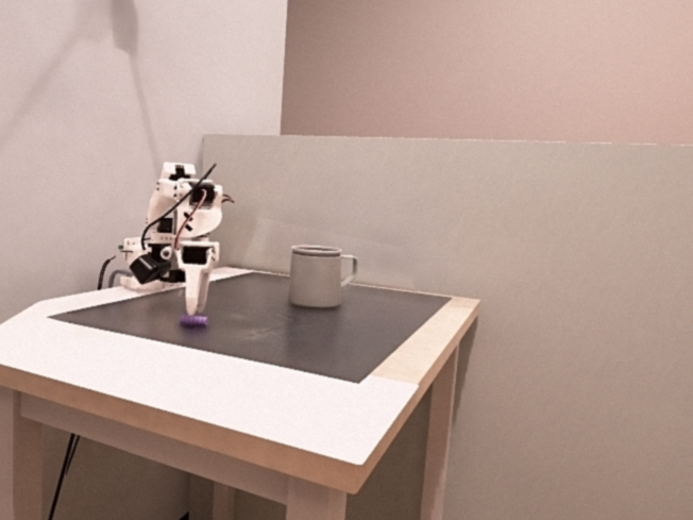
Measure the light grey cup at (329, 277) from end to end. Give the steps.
Real size ≈ 11.3 cm
Opposite edges: (289, 275), (353, 279)
Apparent size = √((353 - 289)² + (279 - 275)²) = 64 px
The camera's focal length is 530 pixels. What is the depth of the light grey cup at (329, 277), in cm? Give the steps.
Distance = focal length × real size / apparent size = 530 × 11.3 / 64 = 93.6 cm
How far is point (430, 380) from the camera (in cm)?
62.9
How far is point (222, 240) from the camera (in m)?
1.325
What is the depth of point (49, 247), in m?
0.947
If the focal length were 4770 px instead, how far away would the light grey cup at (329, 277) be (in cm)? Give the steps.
Distance = focal length × real size / apparent size = 4770 × 11.3 / 64 = 842.2 cm
